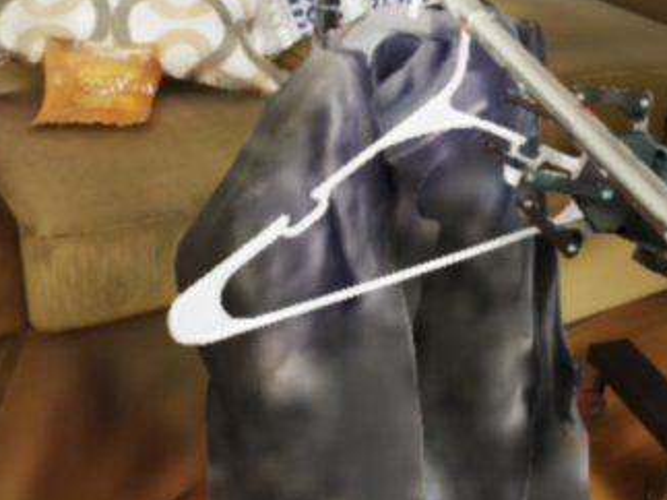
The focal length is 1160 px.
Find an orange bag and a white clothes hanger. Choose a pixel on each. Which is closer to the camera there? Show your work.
Orange bag: pixel (108, 87), depth: about 148.9 cm
White clothes hanger: pixel (201, 315), depth: about 76.6 cm
Depths: 76.6 < 148.9
Closer: white clothes hanger
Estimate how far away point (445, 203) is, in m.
1.087
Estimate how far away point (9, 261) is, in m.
1.274
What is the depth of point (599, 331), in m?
2.032
